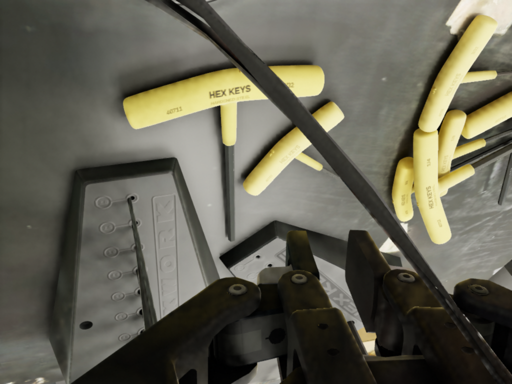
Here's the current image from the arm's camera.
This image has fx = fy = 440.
Moving forward 100 millimeters along where it's aimed, does the hand stay short of point column 20, row 168? (Y/N)
Answer: N
Is the small yellow hex key near column 295, row 138 within 16 millimeters of the gripper's line of approach? (Y/N)
Answer: N
What's the vertical misalignment between the gripper heading and point column 444, row 42, seen in the wrist cam? Report lengths in mm. Just the number. Use signs: + is up.
Answer: 84
Would you say the medium yellow hex key near column 439, row 230 is less than 360 millimeters from the gripper's fingertips? (Y/N)
Answer: Y
